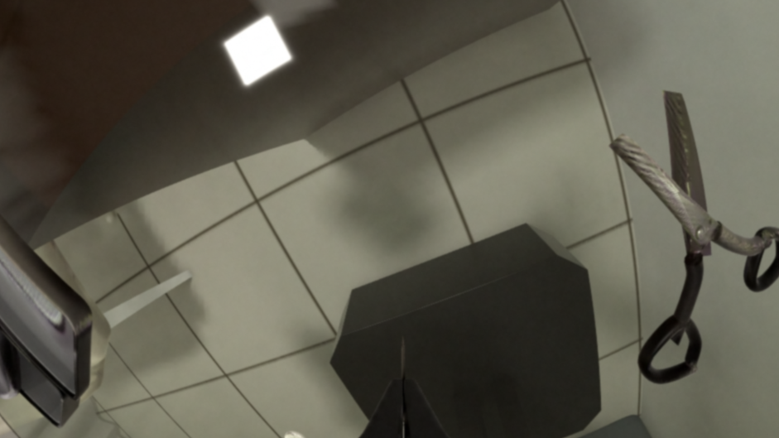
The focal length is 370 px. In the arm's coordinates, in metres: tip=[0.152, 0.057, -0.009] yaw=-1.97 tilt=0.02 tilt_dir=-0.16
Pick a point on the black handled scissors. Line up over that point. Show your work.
Black handled scissors: at (690, 203)
Spot straight below the gripper: (402, 324)
Offset right in the picture: about 0.118 m
Offset up in the picture: about 0.053 m
Picture right, in the arm's axes = (cos(yaw), sin(yaw)) = (cos(-1.97), sin(-1.97)) = (-0.389, -0.921)
Picture up, in the arm's axes = (-sin(yaw), cos(yaw)) = (0.921, -0.389)
Move = offset right * picture right + offset up * picture up = 0.118 * (-0.389, -0.921) + 0.053 * (0.921, -0.389) = (0.003, -0.129) m
Goal = tip + move = (0.152, 0.057) + (0.003, -0.129) = (0.155, -0.072) m
Length of the move = sqrt(0.003^2 + (-0.129)^2) = 0.129 m
Already lined up (within 0.02 m)? 0.129 >= 0.02, so no
